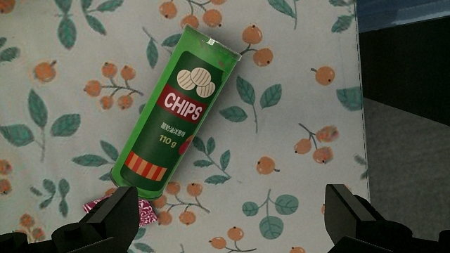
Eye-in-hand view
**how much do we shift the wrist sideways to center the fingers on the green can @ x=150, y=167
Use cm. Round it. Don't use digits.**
nine centimetres left

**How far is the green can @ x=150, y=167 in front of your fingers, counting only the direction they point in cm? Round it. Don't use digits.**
nineteen centimetres

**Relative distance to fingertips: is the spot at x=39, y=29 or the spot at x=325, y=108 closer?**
the spot at x=325, y=108

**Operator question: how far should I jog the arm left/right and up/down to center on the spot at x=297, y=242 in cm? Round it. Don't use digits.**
nine centimetres right and eighteen centimetres down

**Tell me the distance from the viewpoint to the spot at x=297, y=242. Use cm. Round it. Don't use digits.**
forty-four centimetres

